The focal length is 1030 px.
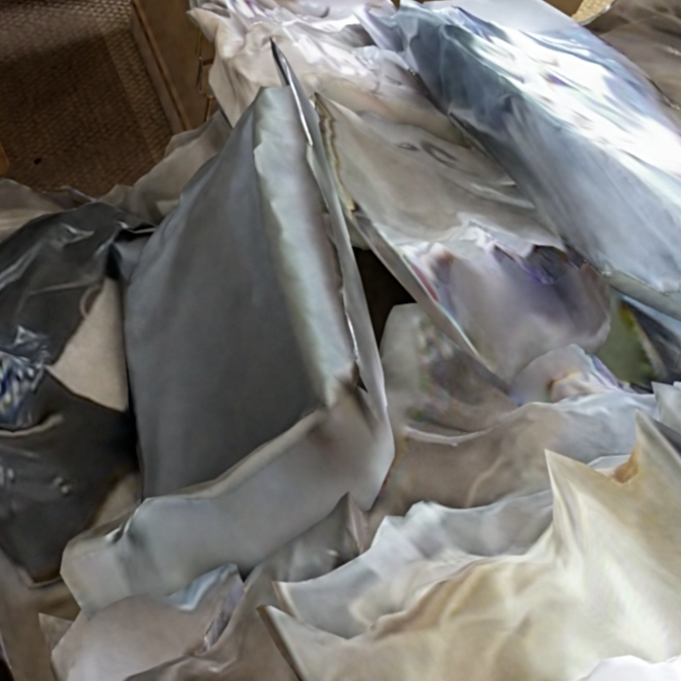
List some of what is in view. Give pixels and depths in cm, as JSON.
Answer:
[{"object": "grey mailer parcel", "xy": [263, 349], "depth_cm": 70.1}]

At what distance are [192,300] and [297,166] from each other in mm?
134

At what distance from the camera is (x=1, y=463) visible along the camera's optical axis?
80.0cm

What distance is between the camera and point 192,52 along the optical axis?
1.069 m

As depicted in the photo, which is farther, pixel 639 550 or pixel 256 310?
pixel 256 310

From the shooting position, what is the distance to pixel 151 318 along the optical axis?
82.4cm

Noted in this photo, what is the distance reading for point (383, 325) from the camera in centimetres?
83.3

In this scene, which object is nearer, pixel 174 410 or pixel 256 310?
pixel 256 310

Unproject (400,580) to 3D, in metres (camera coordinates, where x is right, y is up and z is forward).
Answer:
(0.033, -0.133, 0.583)

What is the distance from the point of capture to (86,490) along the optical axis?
2.623 ft

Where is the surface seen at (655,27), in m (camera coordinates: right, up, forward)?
(0.309, 0.307, 0.993)

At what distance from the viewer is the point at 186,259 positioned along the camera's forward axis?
78.8cm

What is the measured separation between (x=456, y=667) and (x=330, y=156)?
0.384 meters

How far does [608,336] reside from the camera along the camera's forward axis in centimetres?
80.0

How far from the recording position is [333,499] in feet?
2.079

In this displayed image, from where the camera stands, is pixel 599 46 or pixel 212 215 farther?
pixel 599 46

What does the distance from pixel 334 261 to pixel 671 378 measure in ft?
0.939

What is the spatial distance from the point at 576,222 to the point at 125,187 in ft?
1.369
